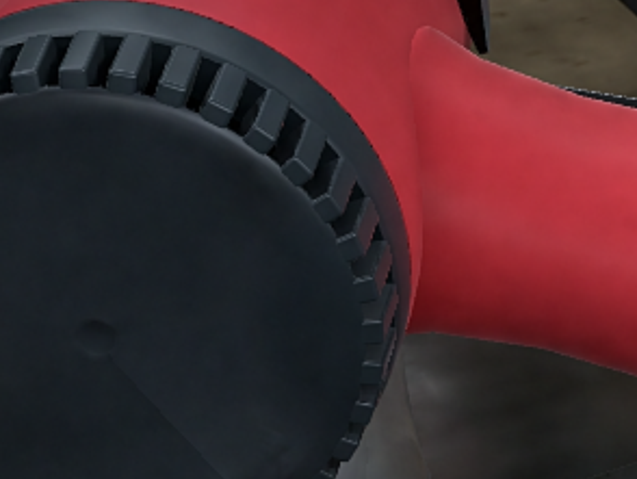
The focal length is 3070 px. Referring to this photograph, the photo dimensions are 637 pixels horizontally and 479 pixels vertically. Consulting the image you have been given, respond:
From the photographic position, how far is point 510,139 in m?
0.410

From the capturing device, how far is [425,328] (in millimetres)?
418

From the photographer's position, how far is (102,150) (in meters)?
0.372

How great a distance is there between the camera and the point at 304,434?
0.387 metres

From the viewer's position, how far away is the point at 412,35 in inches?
16.56

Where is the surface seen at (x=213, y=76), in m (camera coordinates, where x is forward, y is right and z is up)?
(0.377, -0.013, 0.020)

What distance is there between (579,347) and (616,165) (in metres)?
0.025

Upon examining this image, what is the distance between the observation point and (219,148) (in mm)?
370

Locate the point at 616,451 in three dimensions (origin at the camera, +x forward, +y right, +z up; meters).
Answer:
(1.961, 0.190, -0.136)

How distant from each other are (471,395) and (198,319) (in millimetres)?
1642

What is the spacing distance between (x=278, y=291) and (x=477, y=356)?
1.676 metres

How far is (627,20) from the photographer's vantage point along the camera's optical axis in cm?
237.6

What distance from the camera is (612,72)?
2.318 metres
